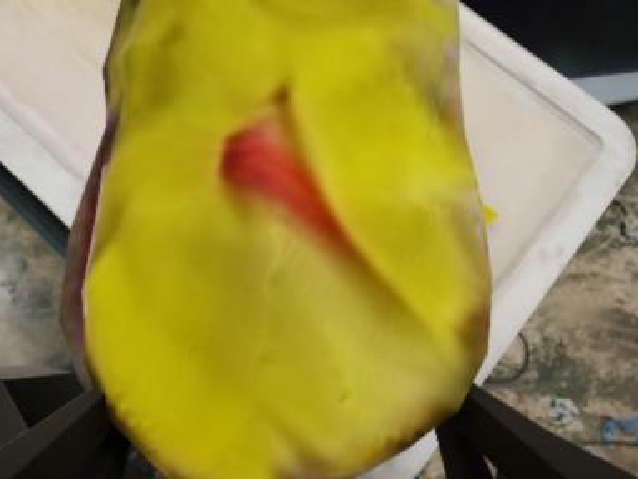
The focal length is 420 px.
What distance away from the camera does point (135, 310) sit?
0.280 feet

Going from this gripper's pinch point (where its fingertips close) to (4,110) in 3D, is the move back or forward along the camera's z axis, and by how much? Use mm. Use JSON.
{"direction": "forward", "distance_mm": 74}

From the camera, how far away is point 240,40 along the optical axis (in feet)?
0.340

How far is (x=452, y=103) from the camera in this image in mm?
113

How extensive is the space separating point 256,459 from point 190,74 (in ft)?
0.290

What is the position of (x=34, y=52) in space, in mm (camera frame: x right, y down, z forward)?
(-133, -87, 191)

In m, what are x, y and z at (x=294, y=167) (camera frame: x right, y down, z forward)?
(-0.005, -0.016, 0.090)

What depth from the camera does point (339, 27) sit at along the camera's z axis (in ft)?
0.364

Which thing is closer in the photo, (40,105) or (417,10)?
(417,10)

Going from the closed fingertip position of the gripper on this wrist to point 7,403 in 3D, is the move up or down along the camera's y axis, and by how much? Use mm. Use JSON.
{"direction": "down", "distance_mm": 177}

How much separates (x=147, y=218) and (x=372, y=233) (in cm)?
4.8

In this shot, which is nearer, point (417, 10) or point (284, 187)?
point (284, 187)

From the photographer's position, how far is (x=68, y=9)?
0.199 metres

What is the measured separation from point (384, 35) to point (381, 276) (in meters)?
0.061

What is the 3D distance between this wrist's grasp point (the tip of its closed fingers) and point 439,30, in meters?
0.101

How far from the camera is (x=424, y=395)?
3.44 inches

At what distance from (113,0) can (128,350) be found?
19.4cm

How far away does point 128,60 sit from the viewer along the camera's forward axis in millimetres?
101

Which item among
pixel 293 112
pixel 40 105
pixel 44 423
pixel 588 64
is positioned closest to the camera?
pixel 44 423

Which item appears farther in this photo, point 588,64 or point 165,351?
point 588,64

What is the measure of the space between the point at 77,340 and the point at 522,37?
97.1 centimetres

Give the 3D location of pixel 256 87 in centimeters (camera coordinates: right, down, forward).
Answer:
(-1.5, -3.7, 10.2)

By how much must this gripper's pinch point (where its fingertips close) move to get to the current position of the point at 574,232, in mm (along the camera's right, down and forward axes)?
(121, -41, 81)

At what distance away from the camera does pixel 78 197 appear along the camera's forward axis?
172 mm

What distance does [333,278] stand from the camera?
0.285 feet

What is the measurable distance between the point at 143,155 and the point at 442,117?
0.077 meters

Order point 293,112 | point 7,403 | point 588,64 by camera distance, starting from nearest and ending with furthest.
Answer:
point 293,112, point 7,403, point 588,64
